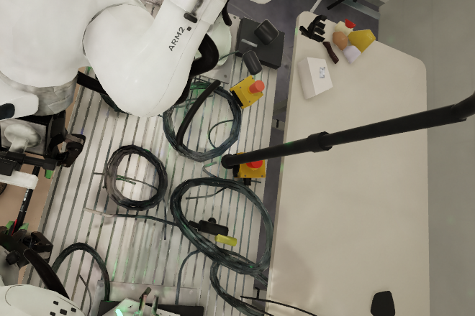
breadth of the small white carton: 87 mm.
